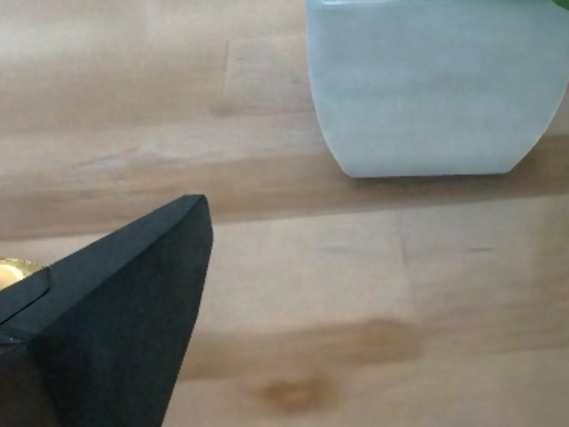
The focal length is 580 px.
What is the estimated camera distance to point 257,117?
201mm

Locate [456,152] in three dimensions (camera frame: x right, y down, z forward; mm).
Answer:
(48, -17, 159)

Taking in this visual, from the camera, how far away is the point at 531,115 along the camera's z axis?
14.3 centimetres

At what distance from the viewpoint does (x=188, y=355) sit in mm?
148

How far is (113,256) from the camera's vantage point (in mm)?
83

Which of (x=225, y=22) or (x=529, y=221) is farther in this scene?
(x=225, y=22)

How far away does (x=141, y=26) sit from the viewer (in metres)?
0.244

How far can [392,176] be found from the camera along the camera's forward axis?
0.578 feet

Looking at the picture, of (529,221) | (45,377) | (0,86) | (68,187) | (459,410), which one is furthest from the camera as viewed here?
(0,86)

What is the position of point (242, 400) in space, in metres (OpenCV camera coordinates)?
(-0.009, 0.043, 0.139)

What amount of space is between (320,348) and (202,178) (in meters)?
0.070

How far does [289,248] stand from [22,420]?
0.106 meters

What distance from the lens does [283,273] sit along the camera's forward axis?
16.0 cm

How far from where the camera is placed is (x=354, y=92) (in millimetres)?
141

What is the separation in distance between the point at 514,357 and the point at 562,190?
0.057 metres

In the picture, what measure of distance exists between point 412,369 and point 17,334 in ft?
0.317

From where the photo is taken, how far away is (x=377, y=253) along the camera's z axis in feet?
0.523

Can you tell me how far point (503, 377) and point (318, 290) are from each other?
0.166 feet

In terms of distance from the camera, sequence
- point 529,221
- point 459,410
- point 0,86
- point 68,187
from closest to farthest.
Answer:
point 459,410
point 529,221
point 68,187
point 0,86

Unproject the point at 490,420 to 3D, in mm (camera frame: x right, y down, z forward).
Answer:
(46, 46, 128)

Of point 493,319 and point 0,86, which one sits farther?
point 0,86

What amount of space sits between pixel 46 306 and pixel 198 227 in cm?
3.7

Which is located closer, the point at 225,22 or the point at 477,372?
the point at 477,372
